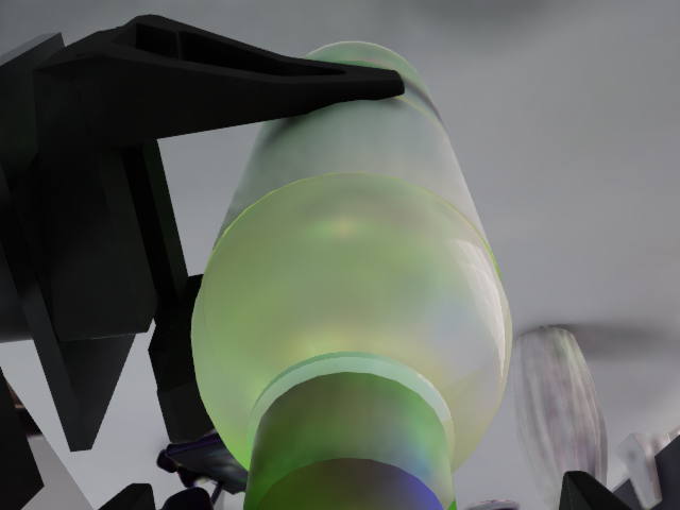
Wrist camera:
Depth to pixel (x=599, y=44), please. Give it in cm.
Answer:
The depth is 34.8 cm.
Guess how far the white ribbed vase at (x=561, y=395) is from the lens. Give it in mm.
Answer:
Maybe 528 mm.
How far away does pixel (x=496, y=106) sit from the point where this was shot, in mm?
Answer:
Approximately 379 mm.
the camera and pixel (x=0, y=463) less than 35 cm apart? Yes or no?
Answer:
Yes.
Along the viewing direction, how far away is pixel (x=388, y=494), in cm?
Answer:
About 10.1 cm from the camera.
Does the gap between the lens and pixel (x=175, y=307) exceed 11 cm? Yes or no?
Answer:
Yes.
